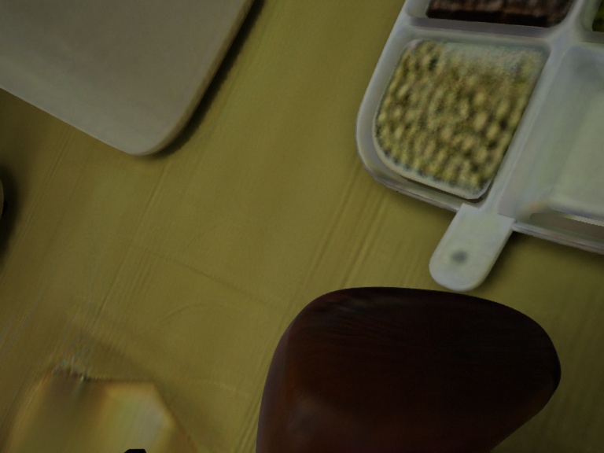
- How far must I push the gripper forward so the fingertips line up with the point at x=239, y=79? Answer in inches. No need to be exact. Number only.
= 12
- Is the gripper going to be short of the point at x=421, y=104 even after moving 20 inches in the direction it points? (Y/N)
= N.
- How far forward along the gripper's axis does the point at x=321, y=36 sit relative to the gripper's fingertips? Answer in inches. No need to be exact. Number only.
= 11
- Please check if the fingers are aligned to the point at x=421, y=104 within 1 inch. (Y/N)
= N.
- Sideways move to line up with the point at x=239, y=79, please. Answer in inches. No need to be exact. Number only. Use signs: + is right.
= -1
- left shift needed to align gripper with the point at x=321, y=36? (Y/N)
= N.
